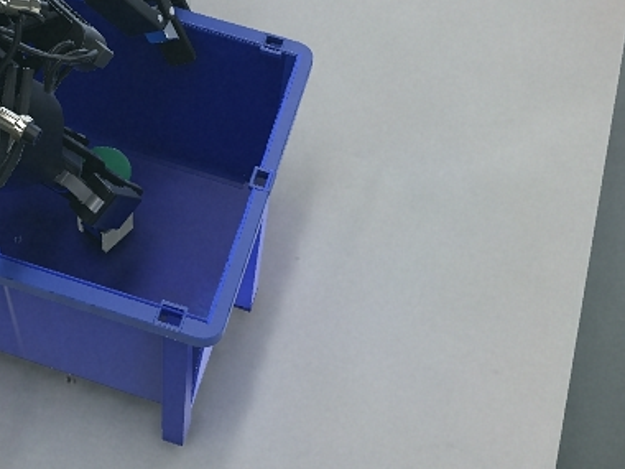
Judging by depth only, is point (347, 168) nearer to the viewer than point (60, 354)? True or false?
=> false
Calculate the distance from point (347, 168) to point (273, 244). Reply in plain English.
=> The distance of point (347, 168) from point (273, 244) is about 99 millimeters.
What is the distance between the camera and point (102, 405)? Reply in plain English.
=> Point (102, 405) lies at roughly 873 millimeters from the camera.
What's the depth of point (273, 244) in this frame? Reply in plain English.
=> The distance from the camera to point (273, 244) is 968 millimeters.
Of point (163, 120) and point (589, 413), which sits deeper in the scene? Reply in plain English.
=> Of point (163, 120) and point (589, 413), the one sitting further away is point (589, 413).
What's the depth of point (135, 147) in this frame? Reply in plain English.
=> The scene depth at point (135, 147) is 979 millimeters.
